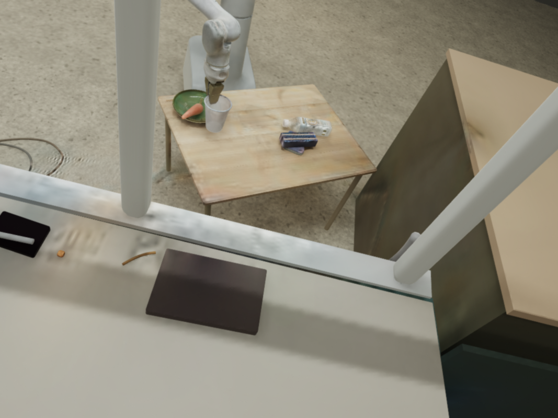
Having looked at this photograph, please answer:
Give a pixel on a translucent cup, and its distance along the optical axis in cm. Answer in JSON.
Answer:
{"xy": [217, 116], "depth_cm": 154.5}

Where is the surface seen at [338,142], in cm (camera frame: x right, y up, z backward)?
(26.6, 29.6, -187.4)

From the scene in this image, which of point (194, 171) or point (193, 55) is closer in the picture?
point (194, 171)

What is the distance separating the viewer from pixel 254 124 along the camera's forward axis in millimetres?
1802

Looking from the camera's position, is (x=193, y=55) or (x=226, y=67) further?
(x=193, y=55)

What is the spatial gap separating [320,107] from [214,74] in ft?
2.275

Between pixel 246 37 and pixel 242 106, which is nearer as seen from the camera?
pixel 242 106

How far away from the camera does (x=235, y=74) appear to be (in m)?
2.156

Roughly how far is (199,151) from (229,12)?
0.734m

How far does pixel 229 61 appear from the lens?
2.082m

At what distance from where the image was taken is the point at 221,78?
58.15 inches

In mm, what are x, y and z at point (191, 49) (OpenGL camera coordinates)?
(-488, 886, -2318)

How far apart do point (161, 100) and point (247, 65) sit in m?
0.788

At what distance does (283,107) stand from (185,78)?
777 millimetres

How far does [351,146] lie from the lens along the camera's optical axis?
74.21 inches

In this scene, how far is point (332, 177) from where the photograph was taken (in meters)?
1.721

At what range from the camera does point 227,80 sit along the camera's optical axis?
2165 millimetres

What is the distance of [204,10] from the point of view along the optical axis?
4.596 ft
